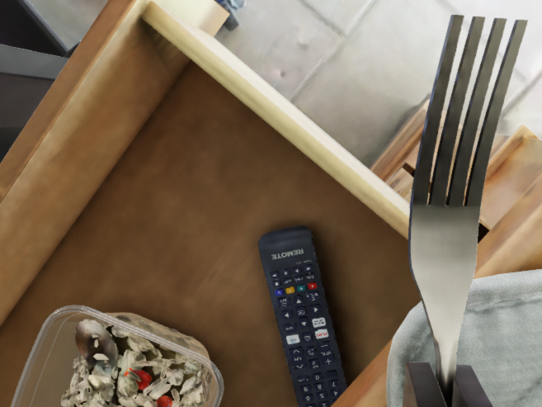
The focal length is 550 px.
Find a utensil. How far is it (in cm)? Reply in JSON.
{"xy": [449, 281], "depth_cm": 15.5}
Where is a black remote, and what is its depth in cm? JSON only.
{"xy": [296, 283], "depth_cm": 43.6}
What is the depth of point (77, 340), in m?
0.429
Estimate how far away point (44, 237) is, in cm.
41.0
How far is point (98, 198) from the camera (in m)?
0.442
